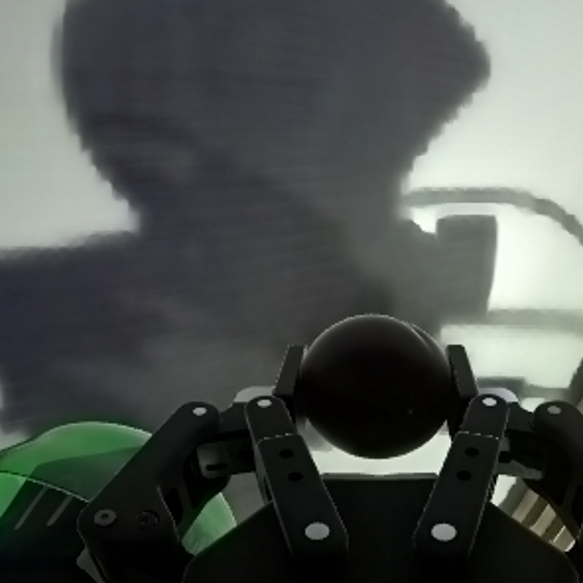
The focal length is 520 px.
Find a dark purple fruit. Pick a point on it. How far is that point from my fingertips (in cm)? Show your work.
Where the fingertips would meet: pixel (376, 364), depth ~ 19.5 cm
Dark purple fruit: pixel (404, 385), depth ~ 15.6 cm
Ahead = object depth - fingertip depth = 15.6 - 19.5 = -3.9 cm
Right of the fingertips ~ 0.8 cm
Down from the fingertips ~ -0.2 cm
Distance = sqrt(ahead**2 + right**2 + down**2) = sqrt((-3.9)**2 + 0.8**2 + (-0.2)**2) = 4.0 cm
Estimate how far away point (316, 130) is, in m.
0.194
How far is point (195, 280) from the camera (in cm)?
21.2
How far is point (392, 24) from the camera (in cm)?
18.3
